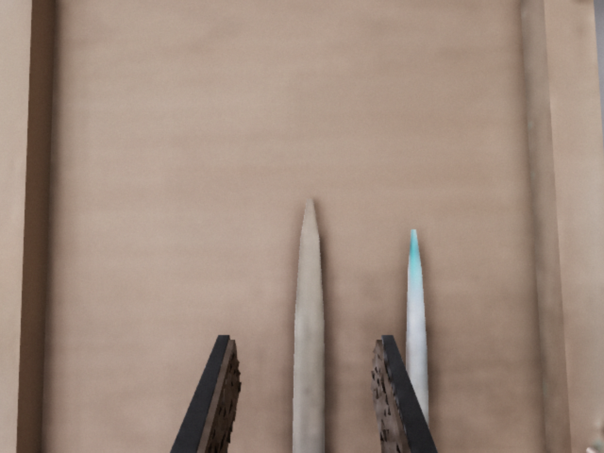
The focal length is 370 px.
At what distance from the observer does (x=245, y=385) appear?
17.9cm

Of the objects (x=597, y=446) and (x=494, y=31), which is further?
(x=494, y=31)

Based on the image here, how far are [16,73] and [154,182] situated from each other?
77 mm

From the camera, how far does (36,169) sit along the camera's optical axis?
0.177m

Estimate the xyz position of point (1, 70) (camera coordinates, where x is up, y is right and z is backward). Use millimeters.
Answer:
(72, -139, -173)

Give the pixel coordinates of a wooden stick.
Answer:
(308, 385)

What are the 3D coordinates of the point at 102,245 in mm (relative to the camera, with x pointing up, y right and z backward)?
(-9, -98, -184)

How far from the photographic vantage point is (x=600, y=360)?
16.0 centimetres

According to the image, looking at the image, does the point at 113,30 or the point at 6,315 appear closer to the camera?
the point at 6,315

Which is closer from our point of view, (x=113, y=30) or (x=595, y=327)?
(x=595, y=327)

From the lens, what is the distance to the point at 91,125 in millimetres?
187

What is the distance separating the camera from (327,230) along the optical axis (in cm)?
18.2

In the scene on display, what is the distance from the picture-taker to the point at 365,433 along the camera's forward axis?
0.177m

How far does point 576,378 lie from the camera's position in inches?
6.27

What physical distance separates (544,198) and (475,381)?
9.4 cm

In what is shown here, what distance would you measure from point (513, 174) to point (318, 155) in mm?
98

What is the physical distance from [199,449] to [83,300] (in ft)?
0.399

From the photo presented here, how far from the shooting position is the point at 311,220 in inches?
7.00
